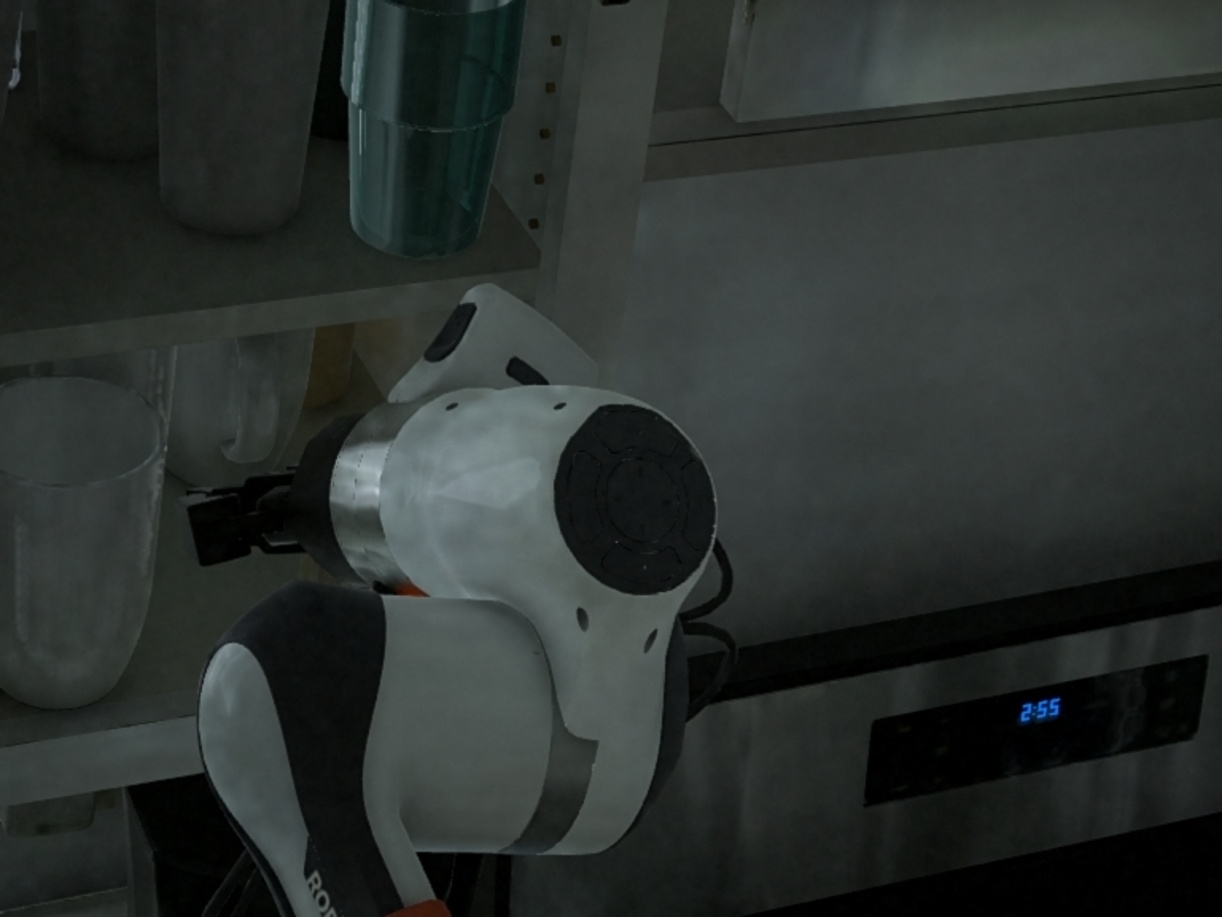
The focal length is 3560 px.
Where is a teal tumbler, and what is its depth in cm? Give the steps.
Location: (438, 99)
Edges: (348, 120), (500, 131)
Span in pixels = sqrt((500 - 348)**2 + (131 - 120)**2) = 152 px
Actual span ~ 7.3 cm
Depth = focal length * actual span / span in pixels = 3560 * 7.3 / 152 = 171.0 cm
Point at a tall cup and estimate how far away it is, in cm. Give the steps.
Location: (236, 163)
Edges: (159, 117), (311, 117)
Span in pixels = 311 - 159 = 152 px
Actual span ~ 7.2 cm
Depth = focal length * actual span / span in pixels = 3560 * 7.2 / 152 = 168.6 cm
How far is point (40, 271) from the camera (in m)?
1.672
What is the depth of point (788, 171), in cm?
213.6
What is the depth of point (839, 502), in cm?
232.1
